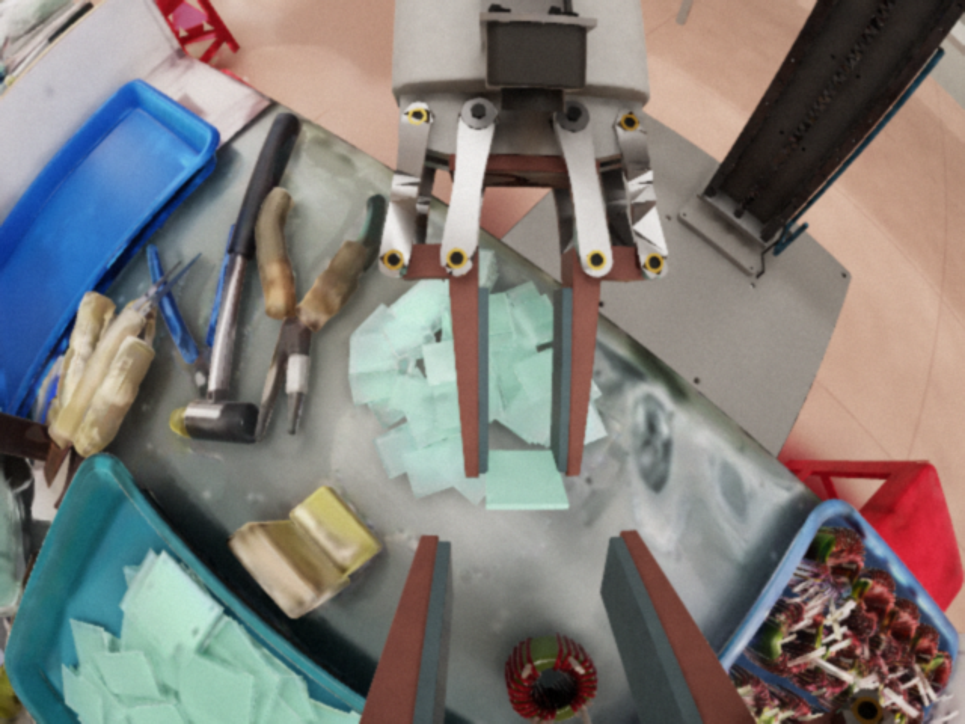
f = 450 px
From the fingertips, the distance to the brown handled pliers at (350, 254) comes to 20.6 centimetres.
In image space, the end effector points at the black handled mallet at (276, 150) after moving up.
Along where the gripper points, the separation between its tips and the green spacer at (513, 481) is 3.4 centimetres.
